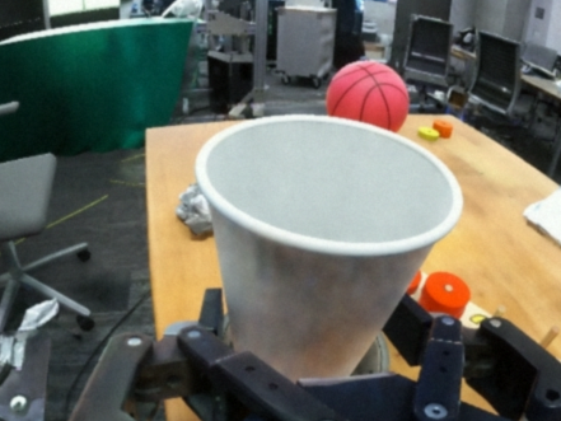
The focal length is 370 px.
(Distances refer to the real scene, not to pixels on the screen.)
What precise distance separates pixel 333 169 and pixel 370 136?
2.3cm

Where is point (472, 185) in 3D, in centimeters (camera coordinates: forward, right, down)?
(45.4, 25.8, -3.4)

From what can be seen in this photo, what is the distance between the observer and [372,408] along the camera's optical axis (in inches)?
3.24

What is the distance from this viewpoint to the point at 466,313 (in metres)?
0.252

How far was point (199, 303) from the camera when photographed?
0.264m

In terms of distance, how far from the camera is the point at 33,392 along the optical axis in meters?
0.295

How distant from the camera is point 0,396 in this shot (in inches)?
11.00

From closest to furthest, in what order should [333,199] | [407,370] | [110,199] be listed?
[333,199] → [407,370] → [110,199]

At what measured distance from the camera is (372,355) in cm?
19.0

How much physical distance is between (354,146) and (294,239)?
0.086m

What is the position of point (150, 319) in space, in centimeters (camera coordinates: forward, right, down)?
(125.0, -46.4, 39.8)

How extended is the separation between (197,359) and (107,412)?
32mm

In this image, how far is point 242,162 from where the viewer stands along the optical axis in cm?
14.8

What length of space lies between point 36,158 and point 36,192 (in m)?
0.279

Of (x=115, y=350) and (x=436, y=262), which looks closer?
(x=115, y=350)

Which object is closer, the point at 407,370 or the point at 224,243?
the point at 224,243

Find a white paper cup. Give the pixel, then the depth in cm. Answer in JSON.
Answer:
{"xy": [327, 224], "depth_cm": 17.8}

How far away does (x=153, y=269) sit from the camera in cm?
28.9
